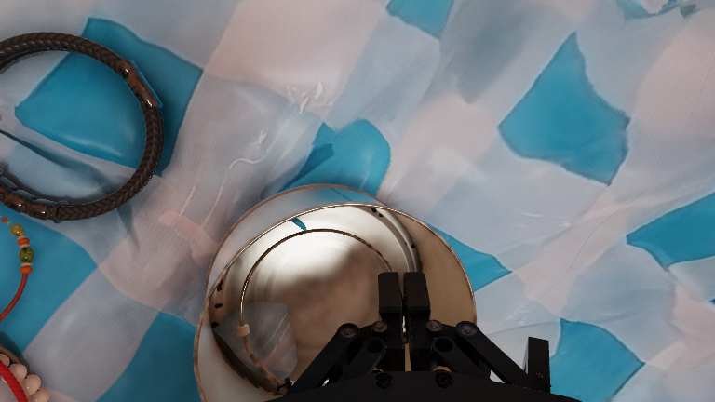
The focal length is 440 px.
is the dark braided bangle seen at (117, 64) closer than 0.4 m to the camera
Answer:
yep
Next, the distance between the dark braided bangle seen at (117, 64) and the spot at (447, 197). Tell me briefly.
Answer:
Somewhere around 0.152 m.
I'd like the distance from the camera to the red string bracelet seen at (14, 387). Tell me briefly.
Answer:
0.169 m.
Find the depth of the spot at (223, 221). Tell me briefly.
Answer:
0.195 m.
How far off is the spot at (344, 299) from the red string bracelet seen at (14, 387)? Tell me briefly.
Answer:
Estimated: 0.133 m.
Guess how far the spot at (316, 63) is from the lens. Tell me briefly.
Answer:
Approximately 0.198 m.
